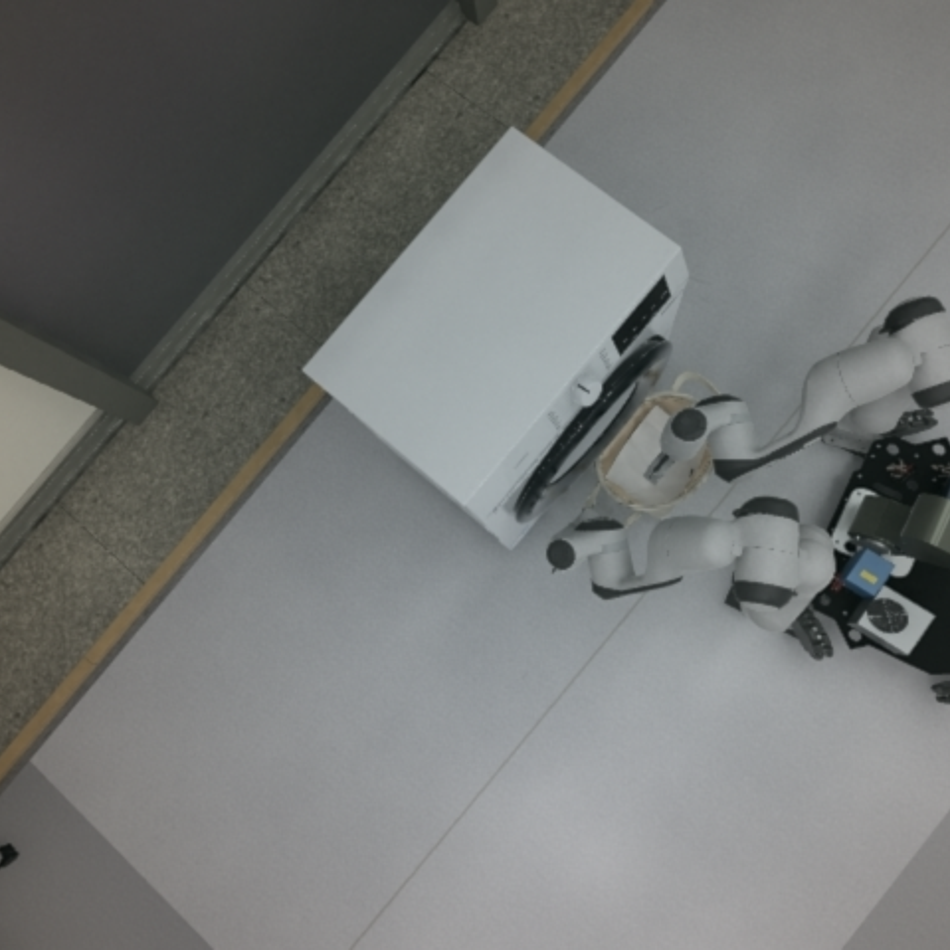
A straight line from the white washing machine near (533, 382) to the robot cart near (945, 570) would be 1.22m long.
The width of the white washing machine is about 0.62m.
The distance between the lens and the robot cart is 2.12m.
